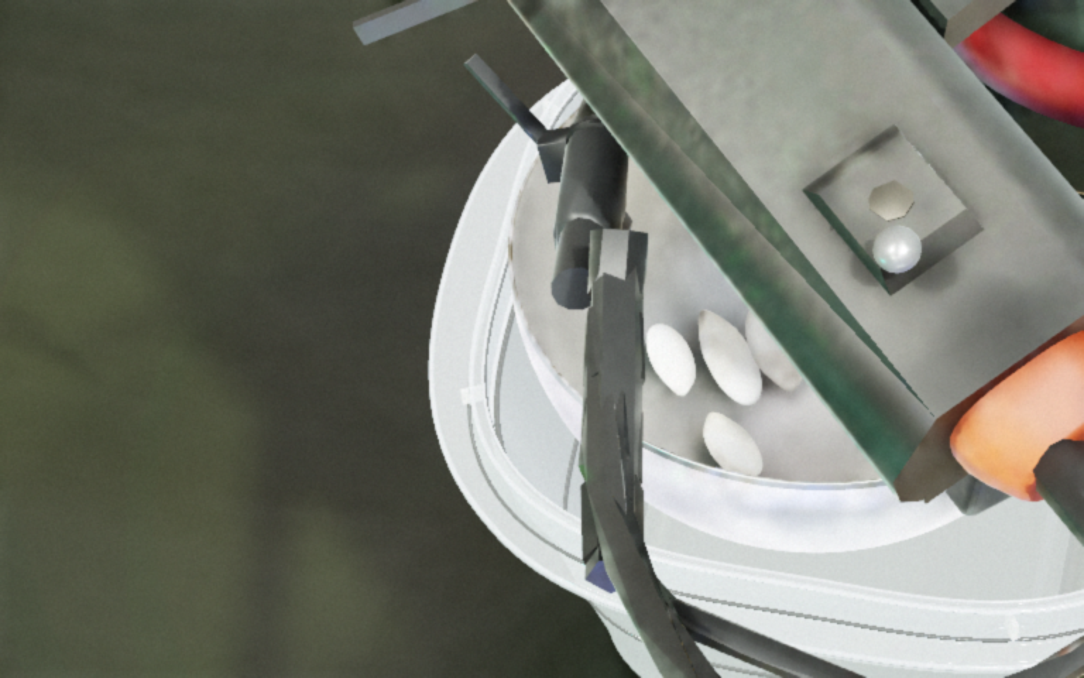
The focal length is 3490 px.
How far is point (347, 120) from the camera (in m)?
0.85
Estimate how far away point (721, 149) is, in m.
0.48
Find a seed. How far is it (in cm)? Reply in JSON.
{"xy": [714, 342], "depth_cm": 73.8}
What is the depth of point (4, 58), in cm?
87.0
